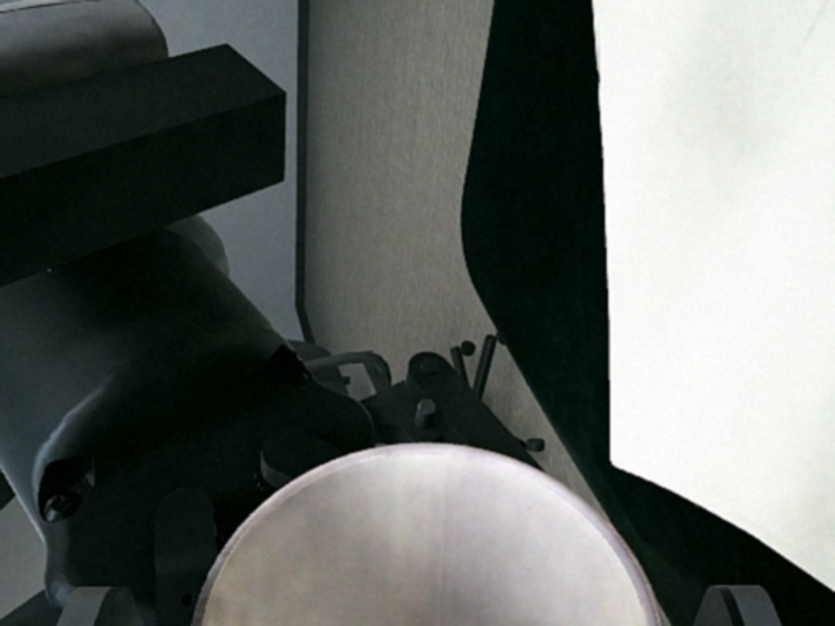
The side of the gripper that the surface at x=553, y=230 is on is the right.
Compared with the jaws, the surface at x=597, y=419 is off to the right.
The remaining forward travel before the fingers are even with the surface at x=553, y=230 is 0.362m.
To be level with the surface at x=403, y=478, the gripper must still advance 0.030m.
